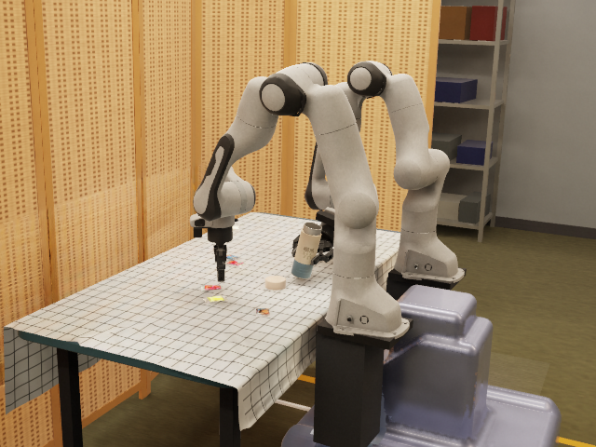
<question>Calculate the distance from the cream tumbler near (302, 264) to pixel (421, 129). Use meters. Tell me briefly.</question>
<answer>Looks like 0.55 meters.</answer>
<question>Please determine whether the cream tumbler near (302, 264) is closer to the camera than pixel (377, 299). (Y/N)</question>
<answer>N.</answer>
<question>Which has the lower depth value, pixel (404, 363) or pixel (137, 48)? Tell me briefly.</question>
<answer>Pixel (404, 363) is the nearer one.</answer>
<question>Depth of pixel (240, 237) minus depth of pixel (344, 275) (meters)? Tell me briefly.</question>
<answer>About 0.87 meters further away.</answer>
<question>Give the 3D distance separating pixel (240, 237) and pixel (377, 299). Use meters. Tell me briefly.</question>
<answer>Looks like 0.98 meters.</answer>
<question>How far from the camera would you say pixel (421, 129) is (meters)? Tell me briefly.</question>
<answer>I'd estimate 2.35 meters.</answer>
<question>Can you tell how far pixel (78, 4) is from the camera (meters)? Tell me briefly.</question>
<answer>Roughly 2.51 meters from the viewpoint.</answer>
